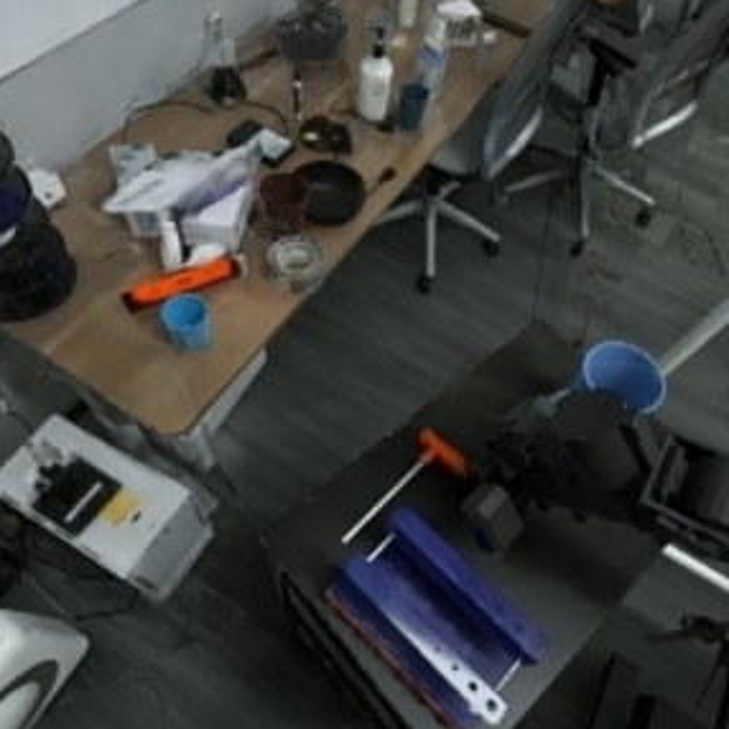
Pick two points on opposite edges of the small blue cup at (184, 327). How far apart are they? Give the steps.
True size ≈ 10.3 cm
Endpoints: (184, 293), (184, 351)
Size in the image = 351 - 293 = 58 px
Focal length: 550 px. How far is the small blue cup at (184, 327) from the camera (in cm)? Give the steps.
Depth = focal length × true size / size in the image = 550 × 10.3 / 58 = 97.7 cm
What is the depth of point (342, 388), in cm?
182.6
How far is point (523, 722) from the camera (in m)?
1.42
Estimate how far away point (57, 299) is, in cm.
102.5
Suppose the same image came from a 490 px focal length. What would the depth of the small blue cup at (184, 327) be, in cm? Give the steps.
Depth = focal length × true size / size in the image = 490 × 10.3 / 58 = 87.0 cm
